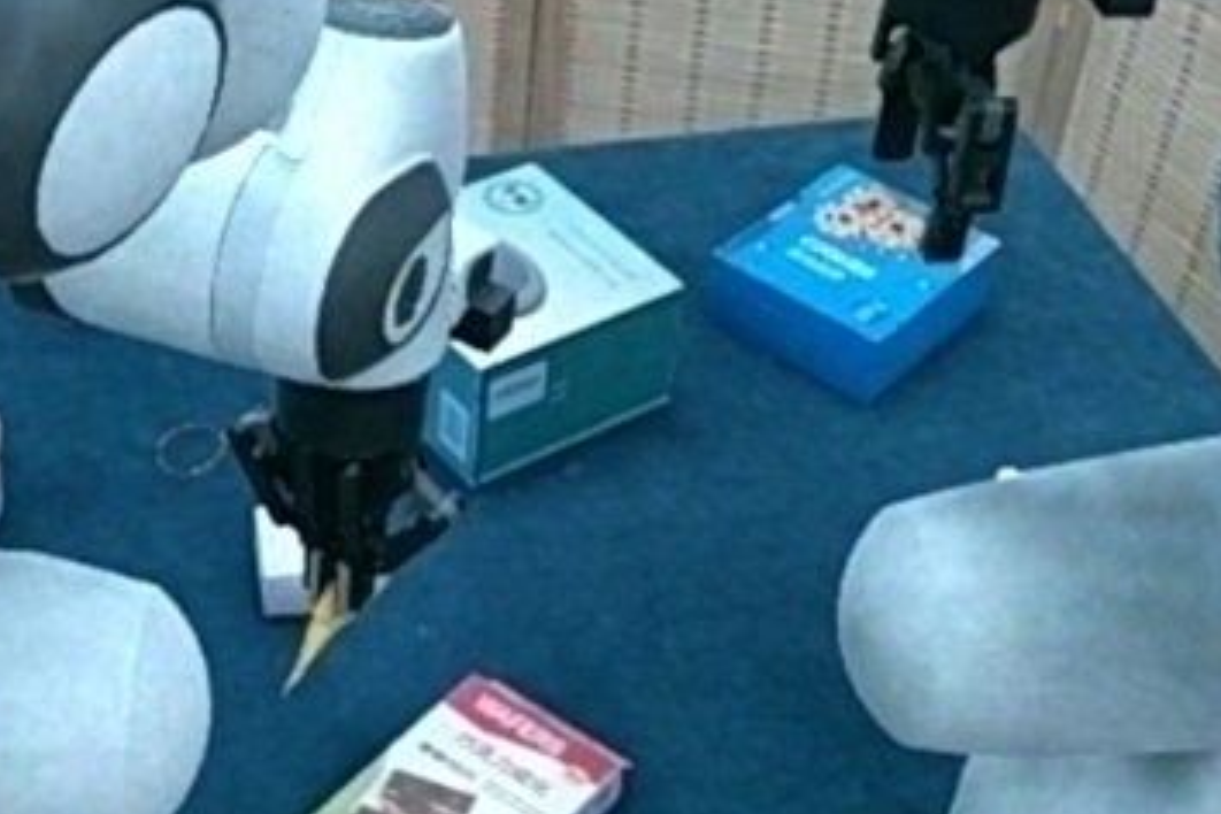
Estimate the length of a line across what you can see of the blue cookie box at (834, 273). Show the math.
Real size ~ 15.9 cm
Edges: (748, 231), (951, 332)
Size in the image = sqrt((951 - 748)**2 + (332 - 231)**2) = 227 px
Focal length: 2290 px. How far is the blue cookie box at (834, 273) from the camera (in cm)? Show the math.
Distance from the camera = focal length * real size / size in the image = 2290 * 15.9 / 227 = 160.4 cm
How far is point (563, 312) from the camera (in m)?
1.427
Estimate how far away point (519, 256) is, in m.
1.467
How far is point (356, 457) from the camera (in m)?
1.085
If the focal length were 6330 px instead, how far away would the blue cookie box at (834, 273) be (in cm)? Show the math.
Distance from the camera = focal length * real size / size in the image = 6330 * 15.9 / 227 = 443.4 cm
